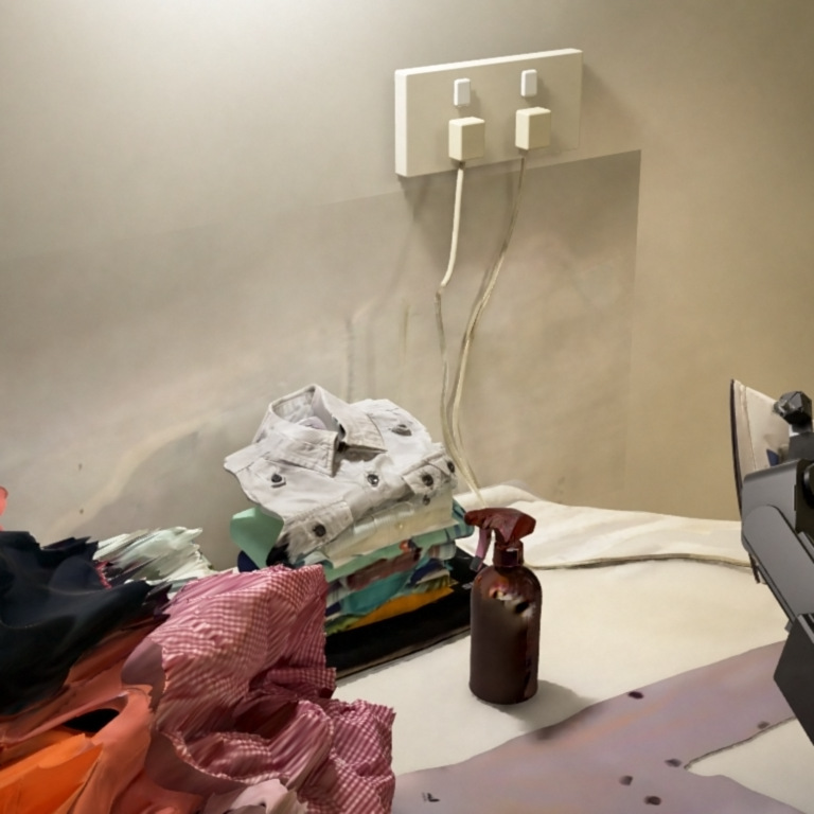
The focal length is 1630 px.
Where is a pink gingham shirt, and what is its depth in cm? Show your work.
Position in the image: (262, 688)
Edges: (258, 570), (258, 783)
Size in the image = 783 - 570 = 213 px
Real size ≈ 16.7 cm
Depth = focal length × real size / size in the image = 1630 × 16.7 / 213 = 127.8 cm
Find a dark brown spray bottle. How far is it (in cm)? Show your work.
Position in the image: (506, 625)
Edges: (504, 704), (507, 569)
Size in the image = √((507 - 504)² + (704 - 569)²) = 135 px
Real size ≈ 14.3 cm
Depth = focal length × real size / size in the image = 1630 × 14.3 / 135 = 172.7 cm
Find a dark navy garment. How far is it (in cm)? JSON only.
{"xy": [55, 609], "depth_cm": 125.2}
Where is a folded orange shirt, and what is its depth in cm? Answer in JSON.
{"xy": [411, 598], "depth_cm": 176.2}
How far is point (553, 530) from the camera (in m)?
2.003
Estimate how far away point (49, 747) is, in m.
1.186
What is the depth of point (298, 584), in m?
1.288
